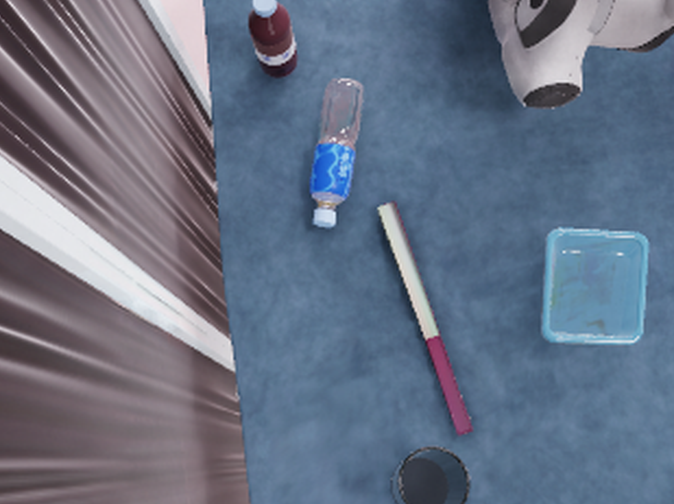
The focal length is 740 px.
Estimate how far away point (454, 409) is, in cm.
97.4
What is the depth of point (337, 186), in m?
1.01
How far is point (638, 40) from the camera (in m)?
0.88
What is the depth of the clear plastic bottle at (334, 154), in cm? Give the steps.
Real size ~ 18.8 cm
Opposite edges: (326, 209), (346, 78)
Size in the image = sqrt((346 - 326)**2 + (209 - 78)**2) = 133 px
Distance from the camera = focal length * real size / size in the image = 740 * 18.8 / 133 = 104.6 cm
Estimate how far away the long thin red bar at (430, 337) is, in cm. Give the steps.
Real size ~ 32.3 cm
Opposite edges: (386, 205), (463, 433)
Size in the image = sqrt((463 - 386)**2 + (433 - 205)**2) = 241 px
Distance from the camera = focal length * real size / size in the image = 740 * 32.3 / 241 = 99.2 cm
